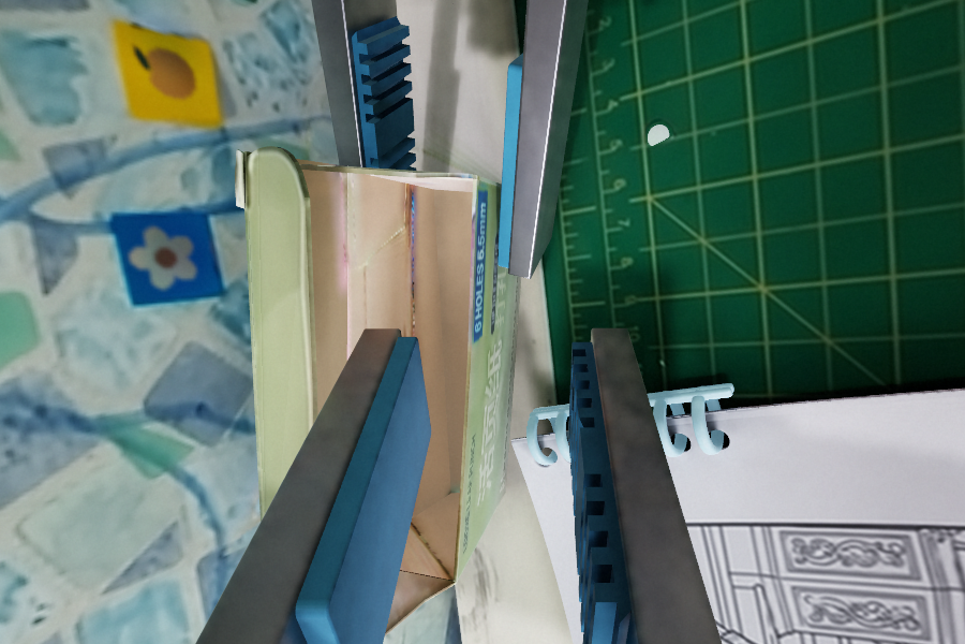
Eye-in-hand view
To get my fingers lined up with pixel x=112, y=396, which way and how far do I move sideways? Answer in millimeters. Number only. Positive means right.
-89
What's the spacing between the jaw tips and pixel x=496, y=1? Answer in millimeters. Number only.
123
What's the remaining forward stroke to pixel x=112, y=396? Answer in millimeters. Number only.
21
